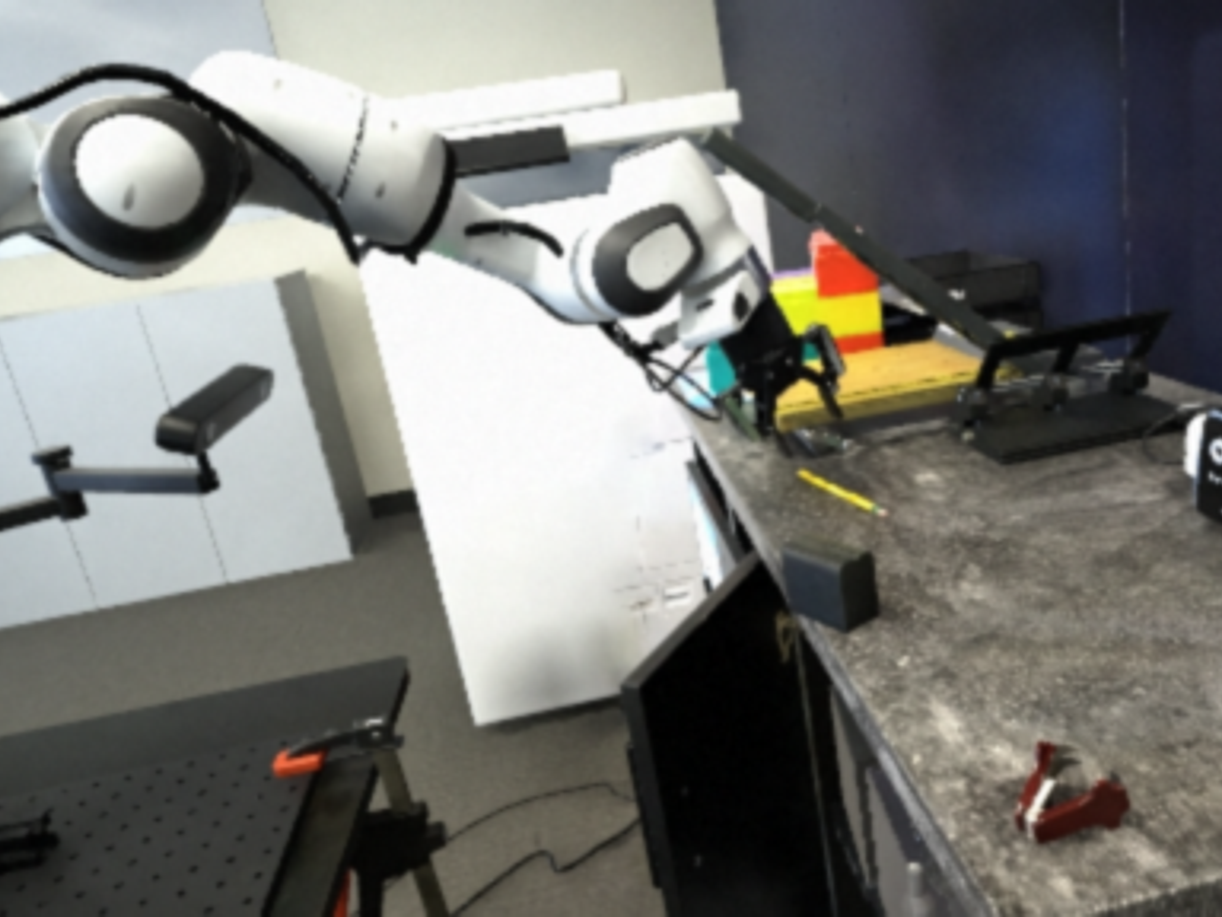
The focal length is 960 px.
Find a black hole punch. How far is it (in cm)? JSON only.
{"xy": [1013, 434], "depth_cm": 109.3}
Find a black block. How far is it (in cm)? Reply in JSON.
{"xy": [822, 571], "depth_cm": 74.2}
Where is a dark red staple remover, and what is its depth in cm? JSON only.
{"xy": [1048, 759], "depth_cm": 52.7}
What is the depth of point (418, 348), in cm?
200.1
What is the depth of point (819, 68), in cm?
255.8
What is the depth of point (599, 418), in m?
2.108
